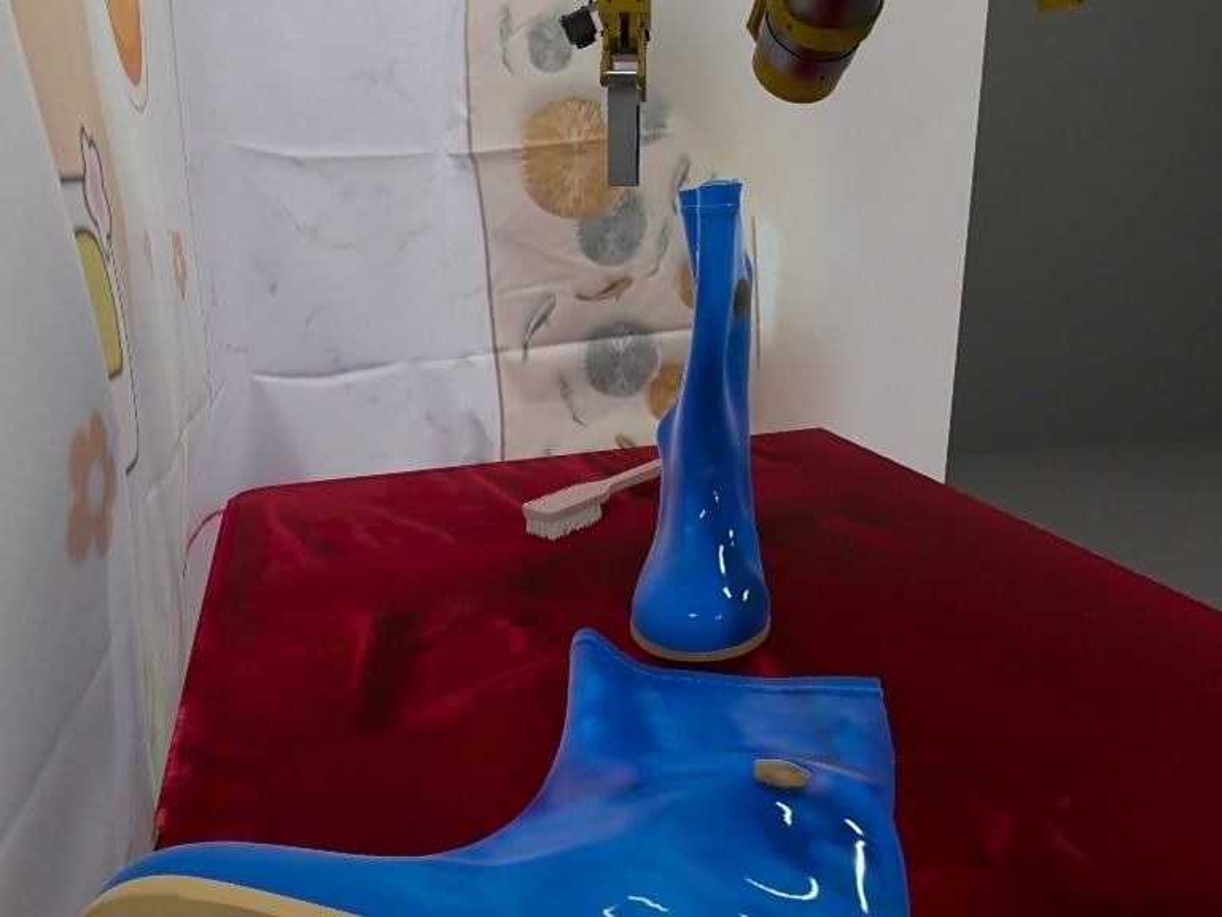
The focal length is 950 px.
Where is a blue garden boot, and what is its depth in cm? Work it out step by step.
Pixel: (683, 605)
Endpoints: (700, 183), (700, 660)
Size in the image = 660 − 183 = 477 px
True size ≈ 27.3 cm
Distance from the camera = focal length × true size / size in the image = 950 × 27.3 / 477 = 54.4 cm
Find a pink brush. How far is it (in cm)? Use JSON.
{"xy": [552, 508], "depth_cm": 73.7}
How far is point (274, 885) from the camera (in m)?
0.263
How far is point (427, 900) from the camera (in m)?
0.271
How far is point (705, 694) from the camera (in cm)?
48.8
